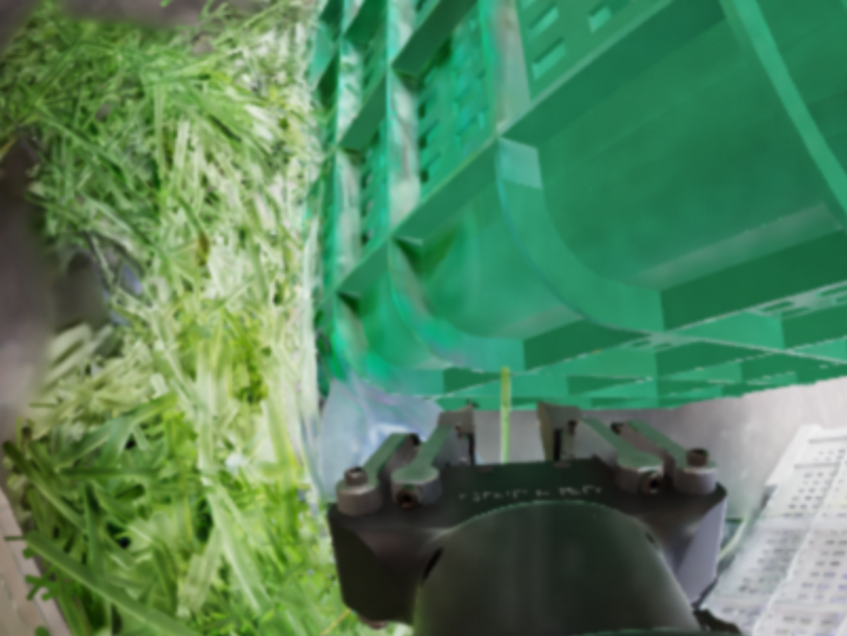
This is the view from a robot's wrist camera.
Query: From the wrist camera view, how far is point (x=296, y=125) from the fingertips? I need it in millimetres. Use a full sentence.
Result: The distance separating point (x=296, y=125) from the fingertips is 305 millimetres.
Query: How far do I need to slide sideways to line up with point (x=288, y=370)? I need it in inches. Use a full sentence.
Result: The lateral shift required before the jaws line up with point (x=288, y=370) is 4.4 inches left.
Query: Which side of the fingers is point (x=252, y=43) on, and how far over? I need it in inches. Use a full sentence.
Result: Relative to the jaws, the side-to-side position of point (x=252, y=43) is 7.4 inches left.
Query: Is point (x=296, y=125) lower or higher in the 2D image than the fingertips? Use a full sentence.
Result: Point (x=296, y=125) is higher in the 2D image.
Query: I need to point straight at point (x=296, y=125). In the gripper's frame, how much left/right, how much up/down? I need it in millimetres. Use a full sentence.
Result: In the end effector's frame, pointing the fingers straight at point (x=296, y=125) calls for a shift of 151 millimetres left and 174 millimetres up.
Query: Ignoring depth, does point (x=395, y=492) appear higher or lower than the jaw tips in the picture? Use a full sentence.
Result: In the picture, point (x=395, y=492) appears lower than the jaw tips.
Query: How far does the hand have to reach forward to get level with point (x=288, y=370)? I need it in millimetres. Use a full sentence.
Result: The along-axis distance from the fingertips to point (x=288, y=370) works out to 52 millimetres.
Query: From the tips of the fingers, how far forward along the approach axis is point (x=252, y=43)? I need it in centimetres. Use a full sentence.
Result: Counting only the direction the gripper points, point (x=252, y=43) is ahead of the jaw tips by 19.1 centimetres.
